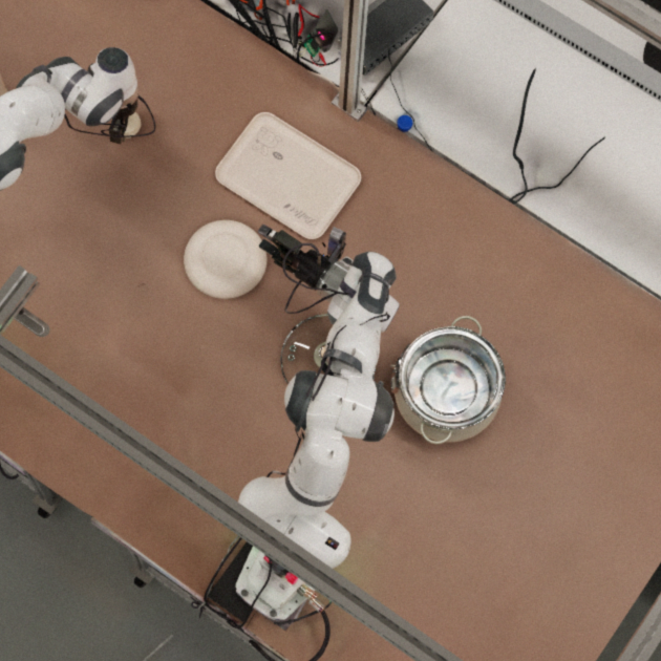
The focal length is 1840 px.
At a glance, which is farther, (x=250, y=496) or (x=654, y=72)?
(x=654, y=72)

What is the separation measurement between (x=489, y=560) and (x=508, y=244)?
30.17 inches

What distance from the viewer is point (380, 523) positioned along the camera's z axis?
4.197m

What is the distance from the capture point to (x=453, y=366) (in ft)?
13.974

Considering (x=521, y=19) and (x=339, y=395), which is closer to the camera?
(x=339, y=395)

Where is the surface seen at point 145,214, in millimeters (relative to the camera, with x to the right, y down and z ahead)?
(-444, -278, 4408)

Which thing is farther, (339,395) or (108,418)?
(339,395)

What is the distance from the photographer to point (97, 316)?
432.8cm

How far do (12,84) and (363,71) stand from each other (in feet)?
2.825

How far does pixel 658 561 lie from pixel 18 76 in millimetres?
1926

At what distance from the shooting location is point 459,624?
4.132m

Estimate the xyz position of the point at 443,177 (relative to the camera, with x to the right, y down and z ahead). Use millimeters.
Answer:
(273, -370, 4455)

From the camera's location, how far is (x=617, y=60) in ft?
14.853

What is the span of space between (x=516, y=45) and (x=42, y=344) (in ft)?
4.543

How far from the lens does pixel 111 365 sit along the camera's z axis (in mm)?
4294

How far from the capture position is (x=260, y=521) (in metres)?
3.009

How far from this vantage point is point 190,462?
423.0 cm

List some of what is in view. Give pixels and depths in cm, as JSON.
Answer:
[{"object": "white tray", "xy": [303, 199], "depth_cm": 442.5}, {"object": "cooking pot", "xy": [459, 369], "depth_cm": 425.7}, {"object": "white plate", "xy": [228, 271], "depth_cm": 434.0}]
